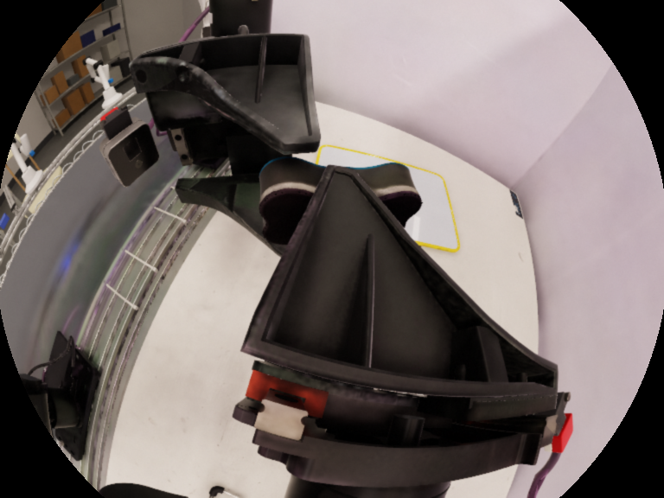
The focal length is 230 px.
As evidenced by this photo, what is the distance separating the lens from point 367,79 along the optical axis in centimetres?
52.8

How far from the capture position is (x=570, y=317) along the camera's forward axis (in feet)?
0.958

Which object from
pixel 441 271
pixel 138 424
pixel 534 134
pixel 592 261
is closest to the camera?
pixel 441 271

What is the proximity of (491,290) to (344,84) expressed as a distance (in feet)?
2.143

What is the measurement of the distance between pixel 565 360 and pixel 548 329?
0.093 m

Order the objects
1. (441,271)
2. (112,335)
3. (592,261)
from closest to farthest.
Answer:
(441,271) → (112,335) → (592,261)

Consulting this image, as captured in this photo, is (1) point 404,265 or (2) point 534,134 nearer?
(1) point 404,265

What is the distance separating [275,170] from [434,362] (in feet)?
0.289

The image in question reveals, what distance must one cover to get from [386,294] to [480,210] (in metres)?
0.547

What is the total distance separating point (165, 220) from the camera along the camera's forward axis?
0.329 meters

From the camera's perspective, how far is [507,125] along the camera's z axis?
47.7 cm

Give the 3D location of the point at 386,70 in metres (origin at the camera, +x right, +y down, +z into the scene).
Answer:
(0.147, -0.485, 0.490)

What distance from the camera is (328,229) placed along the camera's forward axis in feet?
0.250

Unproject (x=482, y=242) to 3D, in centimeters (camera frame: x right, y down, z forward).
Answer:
(32.4, -1.4, 43.0)

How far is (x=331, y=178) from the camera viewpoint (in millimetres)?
87

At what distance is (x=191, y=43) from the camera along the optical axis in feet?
0.231

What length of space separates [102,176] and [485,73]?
989mm

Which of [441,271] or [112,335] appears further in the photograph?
[112,335]

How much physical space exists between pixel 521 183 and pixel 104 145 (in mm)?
975

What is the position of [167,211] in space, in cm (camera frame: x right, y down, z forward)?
(-29.9, -6.8, 34.5)

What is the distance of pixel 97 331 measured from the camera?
21.5 cm

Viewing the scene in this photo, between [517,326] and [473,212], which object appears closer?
[517,326]

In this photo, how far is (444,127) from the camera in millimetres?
575
